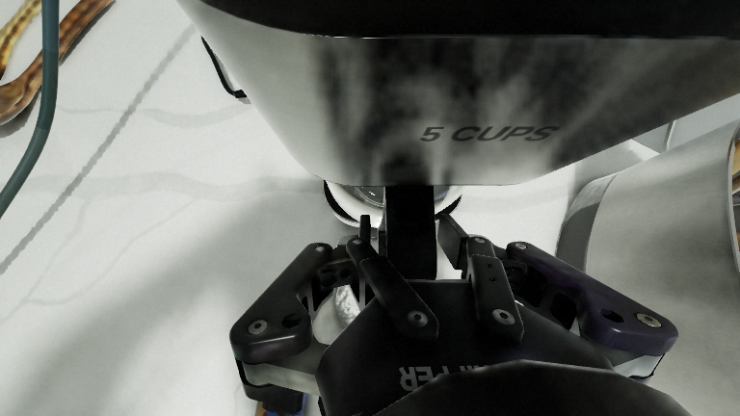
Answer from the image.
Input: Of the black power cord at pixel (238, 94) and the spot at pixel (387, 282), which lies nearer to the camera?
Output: The spot at pixel (387, 282)
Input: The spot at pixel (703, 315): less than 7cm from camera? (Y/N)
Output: N
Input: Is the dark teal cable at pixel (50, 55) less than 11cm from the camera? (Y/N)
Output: N
